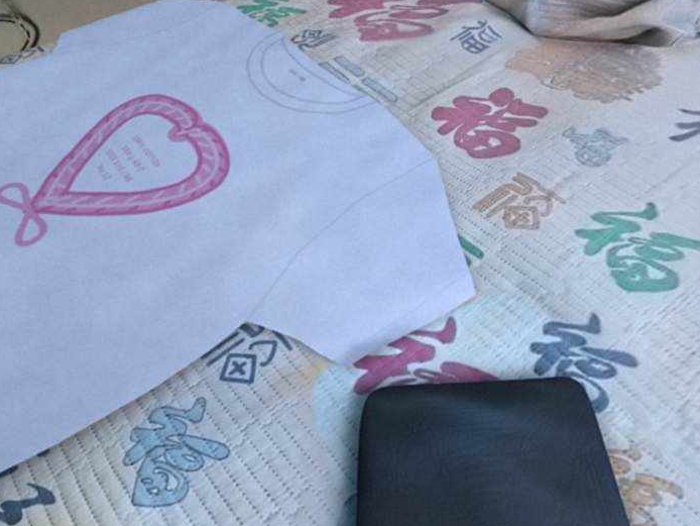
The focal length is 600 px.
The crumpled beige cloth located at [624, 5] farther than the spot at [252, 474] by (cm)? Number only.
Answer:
25.6
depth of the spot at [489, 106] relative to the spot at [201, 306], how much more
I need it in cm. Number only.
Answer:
15.7
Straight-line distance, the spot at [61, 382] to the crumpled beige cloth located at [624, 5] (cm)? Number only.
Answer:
68.9
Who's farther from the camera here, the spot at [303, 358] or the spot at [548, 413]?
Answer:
spot at [303, 358]
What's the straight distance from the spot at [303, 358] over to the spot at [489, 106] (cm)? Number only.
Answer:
37.2
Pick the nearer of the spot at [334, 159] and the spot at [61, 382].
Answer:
spot at [61, 382]
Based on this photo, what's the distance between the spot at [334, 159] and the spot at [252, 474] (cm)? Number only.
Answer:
33.0
